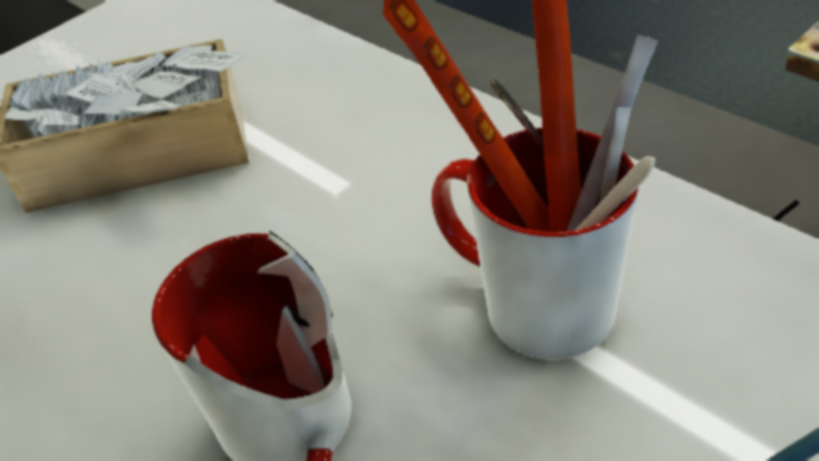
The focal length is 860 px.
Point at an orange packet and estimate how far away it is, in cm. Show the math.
Position in the image: (559, 149)
Opposite edges: (542, 116), (575, 113)
Size in the image = √((575 − 542)² + (116 − 113)²) = 33 px
Actual size ≈ 1.9 cm
Depth = focal length × actual size / size in the image = 860 × 1.9 / 33 = 49.5 cm
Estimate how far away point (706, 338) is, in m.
0.51
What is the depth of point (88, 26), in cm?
87.1
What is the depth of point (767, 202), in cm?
180.7
